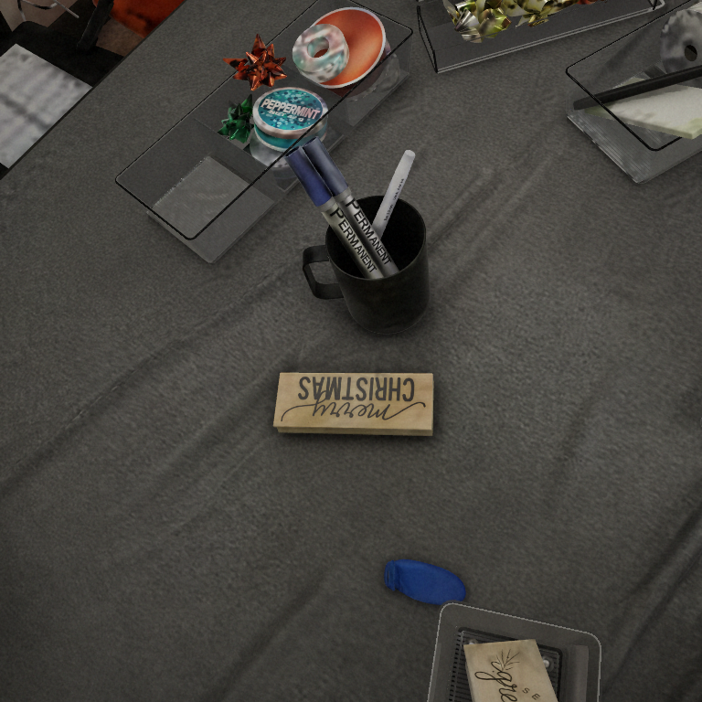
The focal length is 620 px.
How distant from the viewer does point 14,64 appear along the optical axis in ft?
4.164

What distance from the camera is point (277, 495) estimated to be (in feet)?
1.754

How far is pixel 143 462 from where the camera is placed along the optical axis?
56.8 centimetres

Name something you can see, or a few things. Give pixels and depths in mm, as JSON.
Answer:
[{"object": "wooden block", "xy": [313, 413], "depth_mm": 533}]

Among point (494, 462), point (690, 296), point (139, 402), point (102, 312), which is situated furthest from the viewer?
point (102, 312)

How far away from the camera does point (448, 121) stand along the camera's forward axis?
0.677 metres

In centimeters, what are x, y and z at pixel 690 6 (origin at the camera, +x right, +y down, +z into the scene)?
(33.1, -33.6, 60.7)

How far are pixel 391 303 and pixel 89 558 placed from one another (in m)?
0.341

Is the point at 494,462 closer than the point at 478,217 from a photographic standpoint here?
Yes

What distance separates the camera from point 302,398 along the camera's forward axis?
540mm

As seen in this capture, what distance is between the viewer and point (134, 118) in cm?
76.1

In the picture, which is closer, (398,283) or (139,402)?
(398,283)

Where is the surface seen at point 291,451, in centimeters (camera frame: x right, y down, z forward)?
(-5.3, 8.8, 54.8)

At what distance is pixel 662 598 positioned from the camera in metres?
0.445

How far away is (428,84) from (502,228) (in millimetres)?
215

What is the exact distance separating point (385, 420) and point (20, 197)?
53.0 cm

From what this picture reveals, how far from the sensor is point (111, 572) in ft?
1.740

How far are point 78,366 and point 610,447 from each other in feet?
1.649
